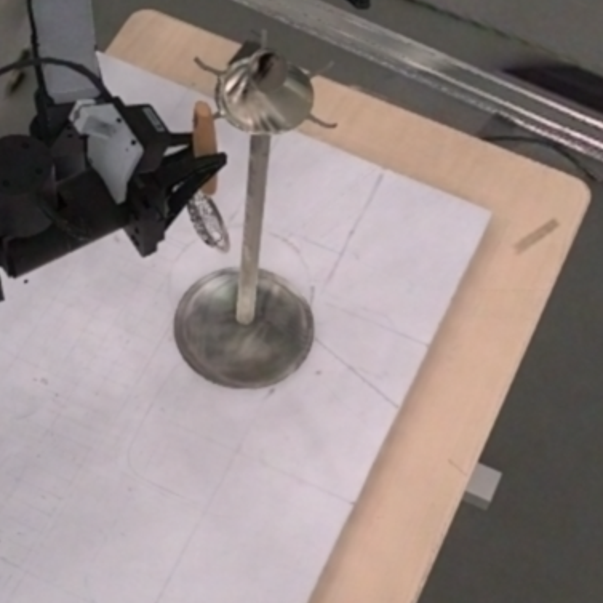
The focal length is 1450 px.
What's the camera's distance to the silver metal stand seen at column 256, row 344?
1.51 m.

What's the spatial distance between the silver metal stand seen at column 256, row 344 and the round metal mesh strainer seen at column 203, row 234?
0.22 m.

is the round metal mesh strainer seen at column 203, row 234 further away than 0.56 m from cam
Yes.

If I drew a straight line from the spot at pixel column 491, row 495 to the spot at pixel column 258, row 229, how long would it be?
0.87 m.

